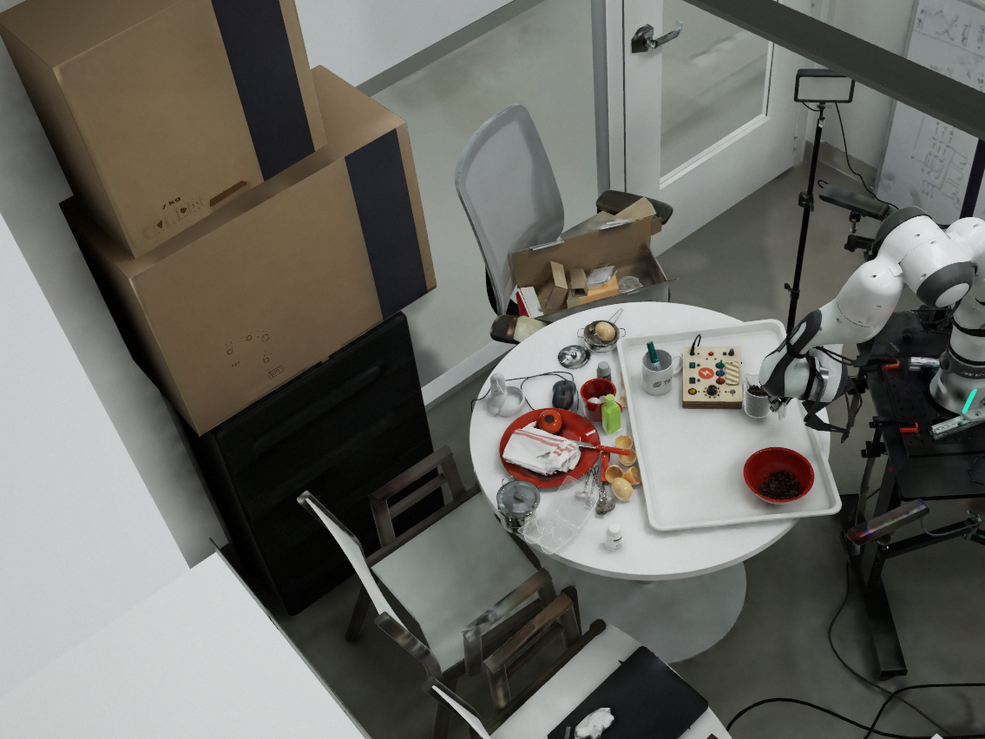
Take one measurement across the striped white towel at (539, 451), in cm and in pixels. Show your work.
Real size ≈ 15.9 cm
Edges: (508, 440), (567, 461)
Apparent size = √((567 - 508)² + (461 - 440)²) = 63 px
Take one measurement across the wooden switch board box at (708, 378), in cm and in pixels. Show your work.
Real size ≈ 15.1 cm
Edges: (682, 378), (741, 378)
Apparent size = 741 - 682 = 59 px
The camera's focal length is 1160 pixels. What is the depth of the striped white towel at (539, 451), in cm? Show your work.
Distance from the camera = focal length · real size / apparent size = 1160 · 15.9 / 63 = 292.8 cm
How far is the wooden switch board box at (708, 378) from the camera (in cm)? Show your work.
Distance from the camera = focal length · real size / apparent size = 1160 · 15.1 / 59 = 296.9 cm
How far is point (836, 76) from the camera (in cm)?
296.6
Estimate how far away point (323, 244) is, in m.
2.799
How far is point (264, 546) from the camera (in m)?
3.328
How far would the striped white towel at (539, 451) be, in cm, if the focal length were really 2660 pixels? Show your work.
Distance from the camera = focal length · real size / apparent size = 2660 · 15.9 / 63 = 671.3 cm
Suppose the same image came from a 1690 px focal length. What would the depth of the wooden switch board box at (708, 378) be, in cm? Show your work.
Distance from the camera = focal length · real size / apparent size = 1690 · 15.1 / 59 = 432.5 cm
